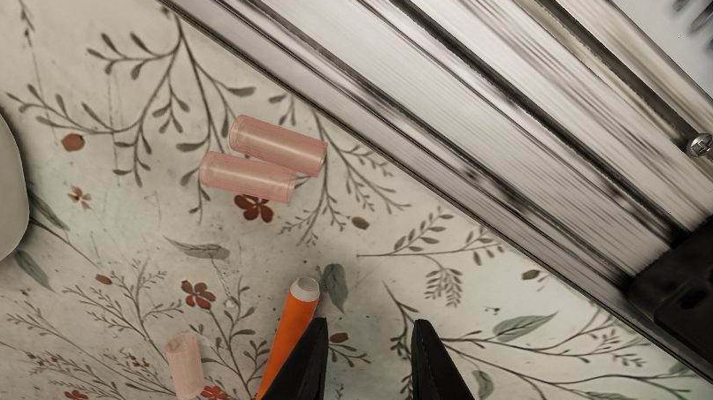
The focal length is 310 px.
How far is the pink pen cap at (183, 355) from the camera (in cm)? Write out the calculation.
Actual span ≈ 3.8 cm
Opposite edges: (178, 333), (194, 398)
Span in pixels = sqrt((194 - 178)^2 + (398 - 333)^2) = 67 px
Depth = focal length * actual span / span in pixels = 310 * 3.8 / 67 = 17.6 cm
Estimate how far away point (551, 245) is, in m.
0.150
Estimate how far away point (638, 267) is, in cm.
15.3
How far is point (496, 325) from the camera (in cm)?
16.8
